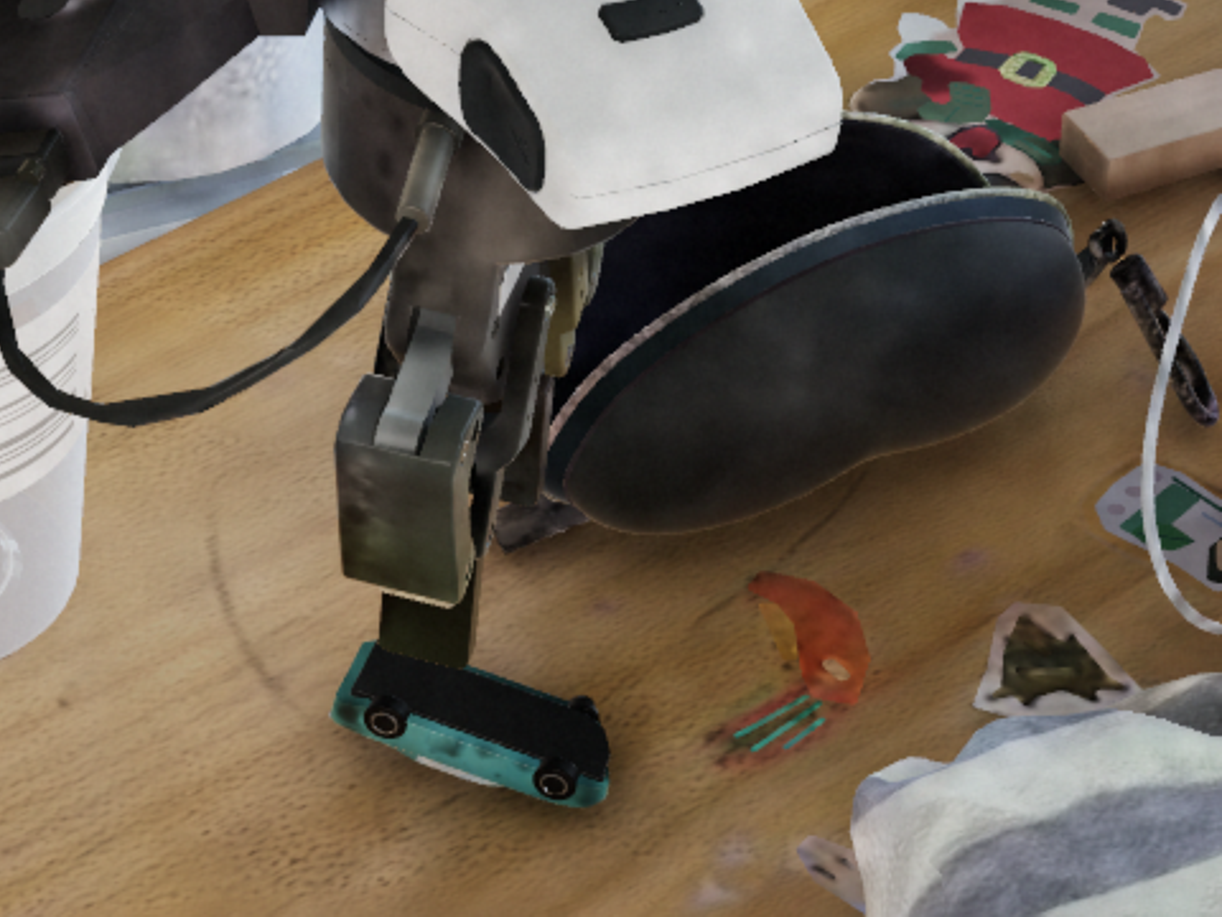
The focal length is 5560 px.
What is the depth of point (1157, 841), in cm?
122.3
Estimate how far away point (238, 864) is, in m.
1.302
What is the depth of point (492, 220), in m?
1.169
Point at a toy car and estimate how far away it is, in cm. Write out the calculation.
Position in the image: (459, 724)
Edge pixels: (338, 687), (608, 760)
Size in the image = √((608 − 338)² + (760 − 687)²) = 280 px
True size ≈ 6.6 cm
Depth = focal length × true size / size in the image = 5560 × 6.6 / 280 = 131.1 cm
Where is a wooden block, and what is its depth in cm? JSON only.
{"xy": [1111, 133], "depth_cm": 150.9}
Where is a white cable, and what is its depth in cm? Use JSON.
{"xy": [1149, 436], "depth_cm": 134.1}
